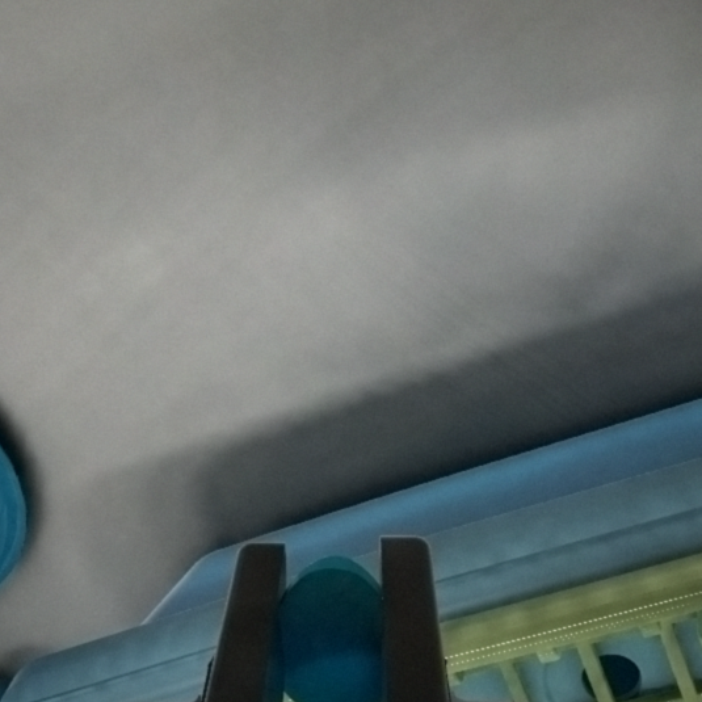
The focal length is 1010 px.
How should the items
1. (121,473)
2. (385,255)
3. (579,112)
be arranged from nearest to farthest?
1. (579,112)
2. (385,255)
3. (121,473)

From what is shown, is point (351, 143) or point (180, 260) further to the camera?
point (180, 260)

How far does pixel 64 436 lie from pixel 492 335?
0.152 metres

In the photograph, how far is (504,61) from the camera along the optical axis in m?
0.286

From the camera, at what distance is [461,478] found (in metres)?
0.328

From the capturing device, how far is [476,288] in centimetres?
31.2

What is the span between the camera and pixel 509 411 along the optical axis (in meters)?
0.327

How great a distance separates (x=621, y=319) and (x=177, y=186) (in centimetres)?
14.3

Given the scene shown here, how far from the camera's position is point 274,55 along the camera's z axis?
29.3 centimetres

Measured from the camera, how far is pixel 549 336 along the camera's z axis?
31.5cm

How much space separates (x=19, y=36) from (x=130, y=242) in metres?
0.069

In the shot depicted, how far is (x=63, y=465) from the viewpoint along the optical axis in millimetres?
356

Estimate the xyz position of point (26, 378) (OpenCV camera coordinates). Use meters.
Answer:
(-0.111, 0.009, 0.345)

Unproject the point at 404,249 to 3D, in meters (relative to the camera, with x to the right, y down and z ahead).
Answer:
(0.017, -0.031, 0.311)

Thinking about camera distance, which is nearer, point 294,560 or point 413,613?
point 413,613

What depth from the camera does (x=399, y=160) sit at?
30.0 cm

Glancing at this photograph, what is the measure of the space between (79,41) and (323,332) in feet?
0.377
